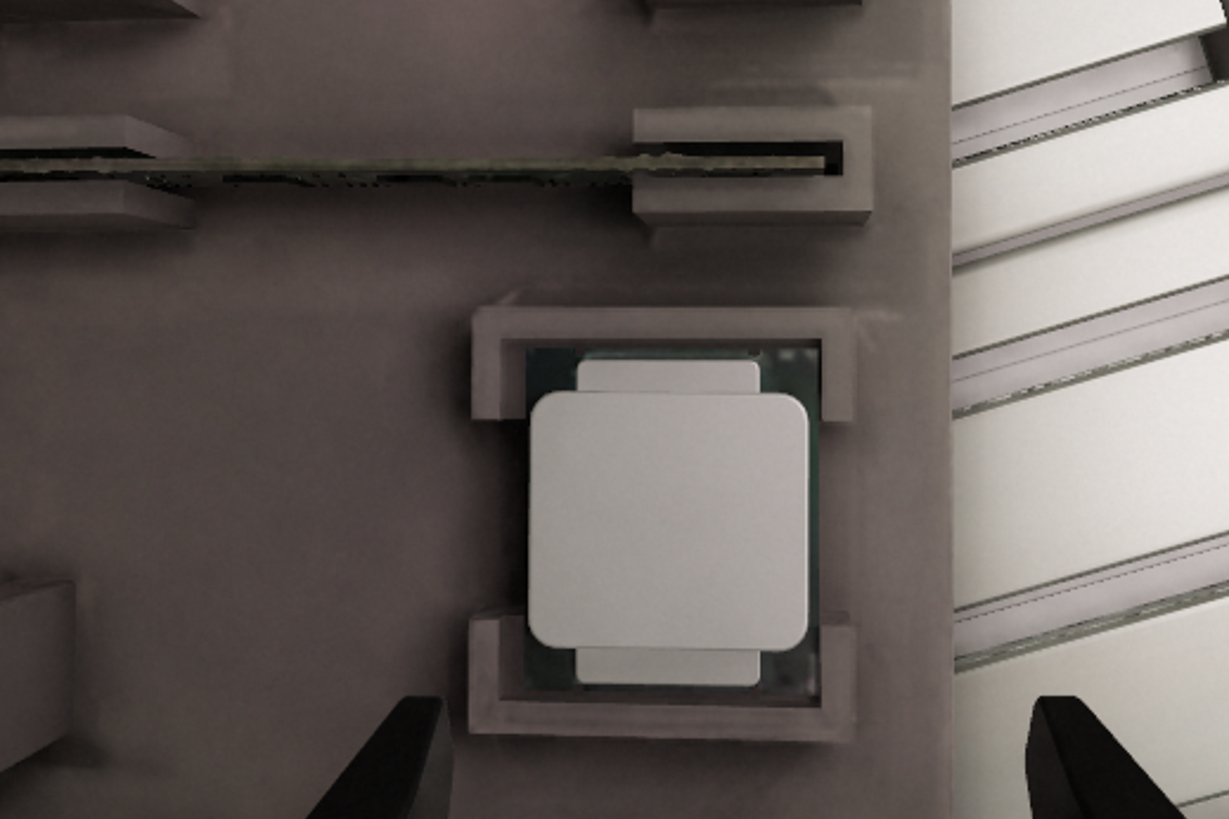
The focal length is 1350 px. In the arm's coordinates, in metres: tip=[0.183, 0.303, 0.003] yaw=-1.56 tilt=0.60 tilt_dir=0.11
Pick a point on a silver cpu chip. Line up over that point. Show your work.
Silver cpu chip: at (676, 540)
Going straight down, the gripper lands at: (757, 611)
Error right in the picture ≈ -0.013 m
Error up in the picture ≈ 0.010 m
Picture right, in the arm's axes = (cos(yaw), sin(yaw)) = (cos(-1.56), sin(-1.56)) = (0.011, -1.000)
Picture up, in the arm's axes = (-sin(yaw), cos(yaw)) = (1.000, 0.011)
Move = error right · picture right + error up · picture up = -0.013 · (0.011, -1.000) + 0.010 · (1.000, 0.011) = (0.010, 0.013) m
Target = tip + move = (0.183, 0.303) + (0.010, 0.013) = (0.193, 0.316) m
Distance to move = √(0.010² + 0.013²) = 0.016 m
Lined up before moving (within 0.02 m)? 0.016 < 0.02, so yes
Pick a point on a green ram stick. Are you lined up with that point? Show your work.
Green ram stick: at (131, 166)
Going straight down, the gripper lands at: (757, 611)
Error right in the picture ≈ -0.090 m
Error up in the picture ≈ 0.066 m
Picture right, in the arm's axes = (cos(yaw), sin(yaw)) = (cos(-1.56), sin(-1.56)) = (0.011, -1.000)
Picture up, in the arm's axes = (-sin(yaw), cos(yaw)) = (1.000, 0.011)
Move = error right · picture right + error up · picture up = -0.090 · (0.011, -1.000) + 0.066 · (1.000, 0.011) = (0.065, 0.091) m
Target = tip + move = (0.183, 0.303) + (0.065, 0.091) = (0.248, 0.394) m
Distance to move = √(0.065² + 0.091²) = 0.112 m
Lined up (within 0.02 m)? 0.112 ≥ 0.02, so no
